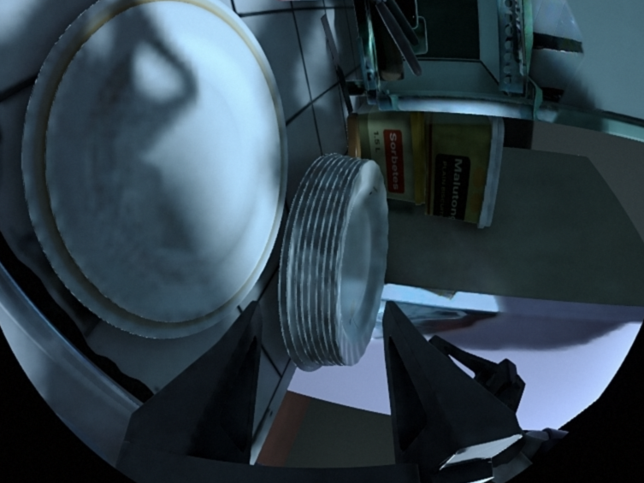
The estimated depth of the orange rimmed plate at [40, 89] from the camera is 0.07 m.
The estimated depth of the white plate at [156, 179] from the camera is 0.14 m.
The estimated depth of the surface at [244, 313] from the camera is 0.12 m.
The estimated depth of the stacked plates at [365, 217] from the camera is 0.39 m.
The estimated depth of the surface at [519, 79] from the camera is 0.32 m.
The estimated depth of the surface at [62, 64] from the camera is 0.08 m.
